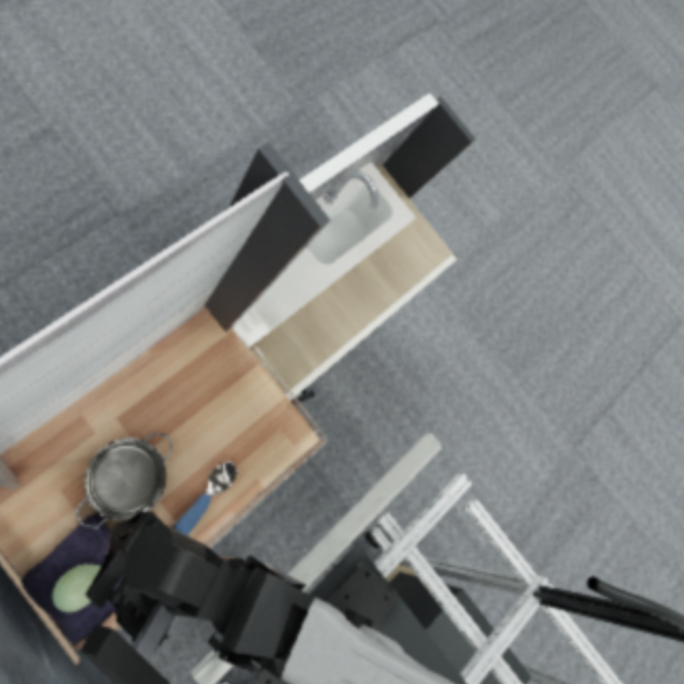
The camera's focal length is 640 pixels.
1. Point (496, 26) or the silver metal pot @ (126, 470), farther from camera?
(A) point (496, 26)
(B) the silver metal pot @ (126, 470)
(A)
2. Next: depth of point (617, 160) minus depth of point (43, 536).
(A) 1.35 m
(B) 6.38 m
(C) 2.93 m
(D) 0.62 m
(A)
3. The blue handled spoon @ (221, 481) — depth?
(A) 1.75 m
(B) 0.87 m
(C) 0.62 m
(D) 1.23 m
(B)
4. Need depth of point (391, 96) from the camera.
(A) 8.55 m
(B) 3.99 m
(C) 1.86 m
(C)
